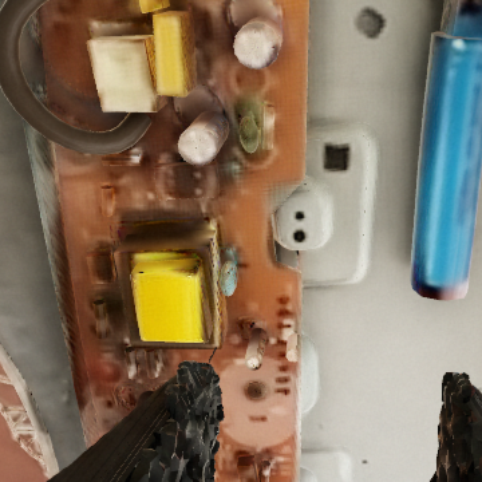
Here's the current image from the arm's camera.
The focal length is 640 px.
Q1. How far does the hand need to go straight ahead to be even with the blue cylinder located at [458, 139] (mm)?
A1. Approx. 89 mm

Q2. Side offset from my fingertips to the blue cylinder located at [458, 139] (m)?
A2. 0.032 m to the right

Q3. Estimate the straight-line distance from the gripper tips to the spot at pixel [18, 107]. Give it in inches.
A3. Approx. 4.1 in

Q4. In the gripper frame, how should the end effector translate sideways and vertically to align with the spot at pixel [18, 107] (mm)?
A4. 76 mm to the left, then 22 mm up

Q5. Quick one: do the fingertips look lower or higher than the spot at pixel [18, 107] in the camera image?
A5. Lower

